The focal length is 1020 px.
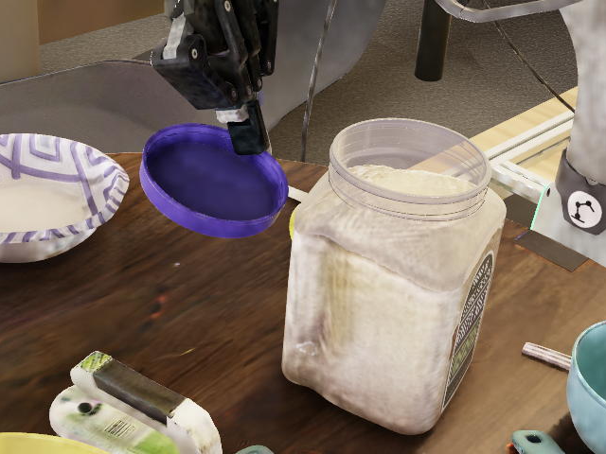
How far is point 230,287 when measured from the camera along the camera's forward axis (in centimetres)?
69.4

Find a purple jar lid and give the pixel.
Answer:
(217, 182)

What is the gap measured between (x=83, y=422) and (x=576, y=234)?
630 millimetres

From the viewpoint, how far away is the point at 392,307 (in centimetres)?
54.4

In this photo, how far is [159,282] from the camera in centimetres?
69.2

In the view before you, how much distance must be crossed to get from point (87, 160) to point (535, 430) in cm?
38.1

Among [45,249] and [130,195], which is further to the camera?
[130,195]

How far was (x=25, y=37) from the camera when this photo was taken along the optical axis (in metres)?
2.299

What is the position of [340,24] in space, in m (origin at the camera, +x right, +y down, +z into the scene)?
(0.086, -0.465, 2.331)

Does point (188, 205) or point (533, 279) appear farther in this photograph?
point (533, 279)

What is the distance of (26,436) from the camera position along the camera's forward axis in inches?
18.82

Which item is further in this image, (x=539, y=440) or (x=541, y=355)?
(x=541, y=355)

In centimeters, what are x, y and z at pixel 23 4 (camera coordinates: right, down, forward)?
(-61.7, -49.2, 225.7)

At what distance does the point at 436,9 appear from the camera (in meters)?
1.491

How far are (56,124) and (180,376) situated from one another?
5.341ft

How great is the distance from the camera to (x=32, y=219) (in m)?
0.740

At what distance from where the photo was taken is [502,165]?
1.308 metres

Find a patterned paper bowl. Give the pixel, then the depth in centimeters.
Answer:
(42, 216), 74.5 centimeters

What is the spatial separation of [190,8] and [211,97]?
5.6 cm
